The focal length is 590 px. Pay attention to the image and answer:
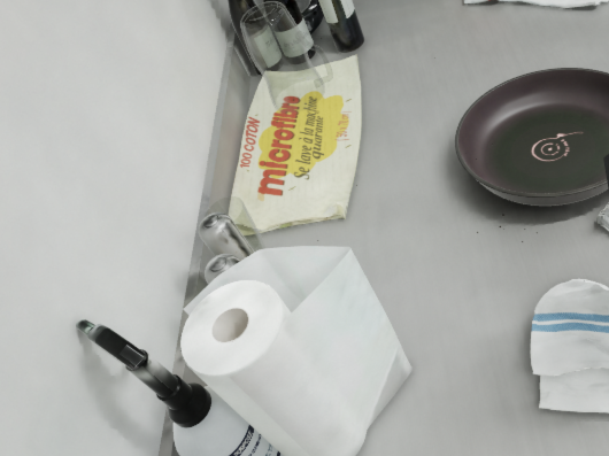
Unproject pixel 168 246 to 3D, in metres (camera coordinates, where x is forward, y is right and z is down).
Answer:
(0.921, -0.207, 0.028)

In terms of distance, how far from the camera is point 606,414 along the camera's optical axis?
67.3 cm

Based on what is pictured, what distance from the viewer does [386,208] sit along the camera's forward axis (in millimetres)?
1029

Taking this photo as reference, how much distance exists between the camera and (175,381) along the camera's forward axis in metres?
0.659

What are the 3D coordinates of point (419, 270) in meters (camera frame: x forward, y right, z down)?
(0.914, 0.183, 0.067)

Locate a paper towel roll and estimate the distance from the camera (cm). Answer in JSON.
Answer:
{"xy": [293, 372], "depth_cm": 61.0}

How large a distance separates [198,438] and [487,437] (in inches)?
13.76

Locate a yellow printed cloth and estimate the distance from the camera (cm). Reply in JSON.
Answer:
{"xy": [275, 155], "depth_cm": 124.0}

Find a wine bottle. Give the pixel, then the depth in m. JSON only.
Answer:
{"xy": [340, 25], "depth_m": 1.363}

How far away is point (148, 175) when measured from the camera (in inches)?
36.28

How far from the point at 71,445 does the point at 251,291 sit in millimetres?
239

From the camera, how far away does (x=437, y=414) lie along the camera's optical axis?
2.474 feet

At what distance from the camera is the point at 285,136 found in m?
1.273

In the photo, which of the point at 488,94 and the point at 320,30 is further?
the point at 320,30

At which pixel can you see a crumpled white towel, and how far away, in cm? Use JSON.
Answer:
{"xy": [608, 364], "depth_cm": 66.3}

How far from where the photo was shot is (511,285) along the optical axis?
83.4 cm

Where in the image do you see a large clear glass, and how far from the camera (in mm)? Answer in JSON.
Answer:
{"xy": [270, 31], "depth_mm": 1184}

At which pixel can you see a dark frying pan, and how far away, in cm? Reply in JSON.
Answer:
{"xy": [583, 111], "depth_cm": 99.5}

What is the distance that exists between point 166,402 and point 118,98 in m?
0.467

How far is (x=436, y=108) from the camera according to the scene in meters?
1.159

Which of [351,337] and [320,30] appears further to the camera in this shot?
[320,30]

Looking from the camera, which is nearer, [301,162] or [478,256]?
[478,256]

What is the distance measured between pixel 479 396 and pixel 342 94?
768 millimetres
